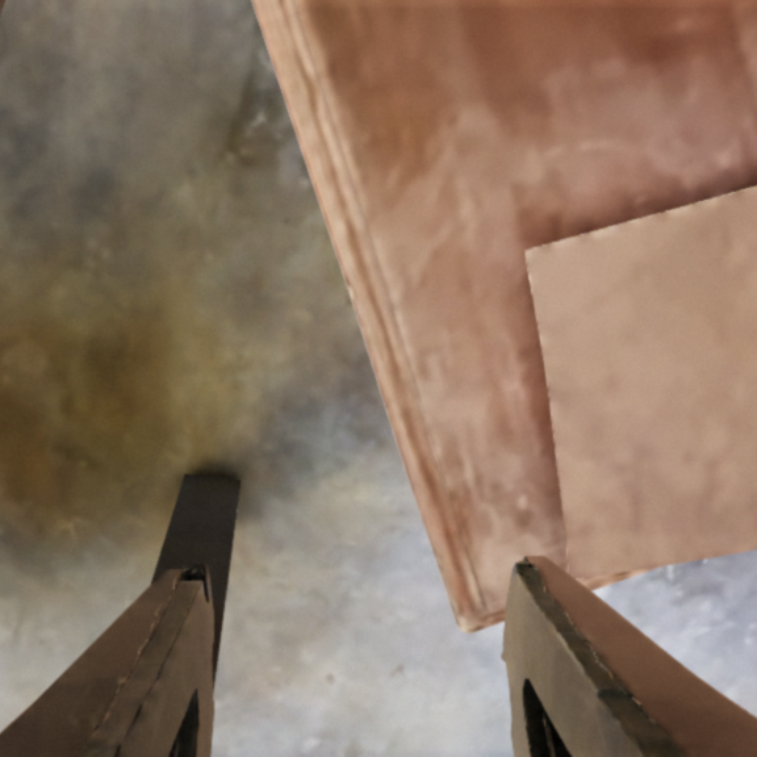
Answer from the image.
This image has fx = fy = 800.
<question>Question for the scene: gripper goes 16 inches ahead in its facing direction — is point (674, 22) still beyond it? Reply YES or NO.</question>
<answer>NO.</answer>
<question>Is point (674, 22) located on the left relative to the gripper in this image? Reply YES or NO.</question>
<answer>NO.</answer>
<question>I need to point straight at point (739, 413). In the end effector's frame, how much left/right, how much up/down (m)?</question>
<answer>In the tool frame, pointing the fingers straight at point (739, 413) calls for a shift of 0.126 meters to the right and 0.062 meters down.</answer>
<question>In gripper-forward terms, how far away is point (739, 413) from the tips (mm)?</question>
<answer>That'd be 143 millimeters.</answer>
